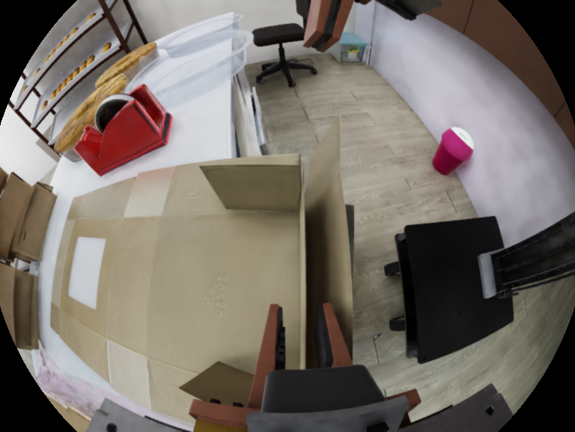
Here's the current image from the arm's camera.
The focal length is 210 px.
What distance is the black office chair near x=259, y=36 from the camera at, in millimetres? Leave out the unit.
1207
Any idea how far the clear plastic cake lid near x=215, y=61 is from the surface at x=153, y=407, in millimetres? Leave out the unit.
622
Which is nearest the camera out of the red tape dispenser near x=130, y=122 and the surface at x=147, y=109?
red tape dispenser near x=130, y=122
